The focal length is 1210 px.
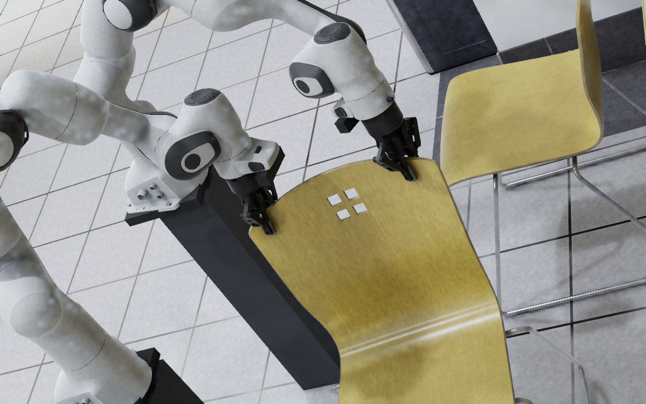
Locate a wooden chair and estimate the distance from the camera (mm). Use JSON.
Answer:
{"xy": [414, 243], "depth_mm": 2466}

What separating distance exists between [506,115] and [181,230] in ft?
2.735

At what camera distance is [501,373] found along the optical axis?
2.386 metres

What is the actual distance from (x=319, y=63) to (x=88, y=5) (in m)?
0.543

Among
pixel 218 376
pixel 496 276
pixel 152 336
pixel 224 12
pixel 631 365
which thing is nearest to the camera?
pixel 224 12

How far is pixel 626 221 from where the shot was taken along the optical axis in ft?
10.297

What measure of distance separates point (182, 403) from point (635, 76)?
175.1 cm

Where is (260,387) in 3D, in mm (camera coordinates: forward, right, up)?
(3372, -175, -519)

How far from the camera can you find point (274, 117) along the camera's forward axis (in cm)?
428.4

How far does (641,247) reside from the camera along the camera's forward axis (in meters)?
3.051

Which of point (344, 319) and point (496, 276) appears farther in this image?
point (496, 276)

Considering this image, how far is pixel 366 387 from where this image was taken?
8.341ft

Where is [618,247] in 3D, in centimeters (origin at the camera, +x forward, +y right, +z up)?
(308.9, 75.7, -11.5)

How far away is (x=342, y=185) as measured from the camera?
2412mm

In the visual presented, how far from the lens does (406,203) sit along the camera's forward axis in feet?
7.918

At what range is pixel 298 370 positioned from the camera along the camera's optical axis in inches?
126.68

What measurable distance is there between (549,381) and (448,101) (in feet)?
2.446

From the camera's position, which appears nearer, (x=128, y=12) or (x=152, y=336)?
(x=128, y=12)
